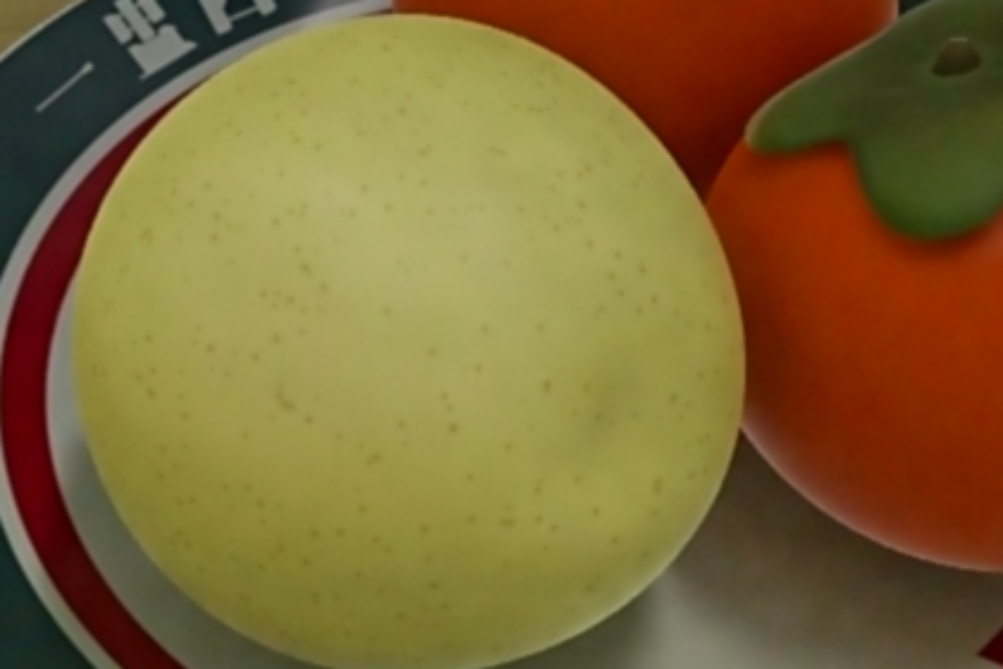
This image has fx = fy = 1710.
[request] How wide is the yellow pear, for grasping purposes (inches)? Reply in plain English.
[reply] About 2.7 in across.
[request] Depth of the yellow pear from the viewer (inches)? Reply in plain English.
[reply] 6.3 in from the camera.
